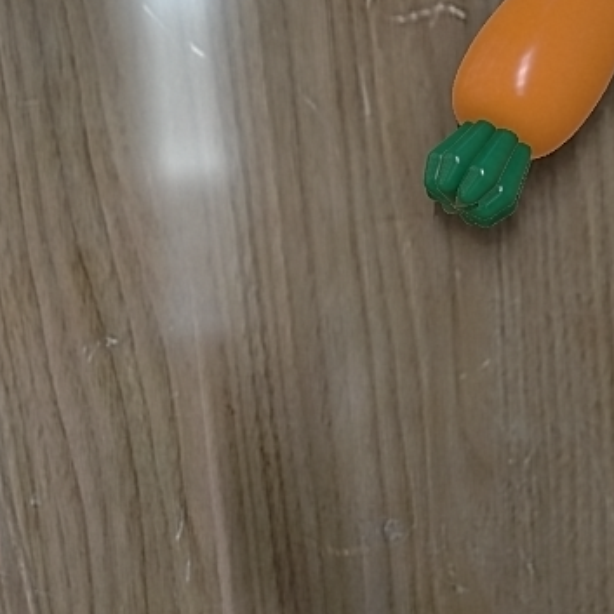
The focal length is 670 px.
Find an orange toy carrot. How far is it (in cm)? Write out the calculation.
Pixel: (562, 7)
Opposite edges: (493, 14), (601, 94)
Apparent size = √((601 - 493)² + (94 - 14)²) = 134 px
True size ≈ 3.4 cm
Distance from the camera = focal length × true size / apparent size = 670 × 3.4 / 134 = 17.0 cm
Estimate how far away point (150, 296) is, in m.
0.215
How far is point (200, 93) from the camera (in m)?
0.204
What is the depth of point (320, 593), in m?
0.229
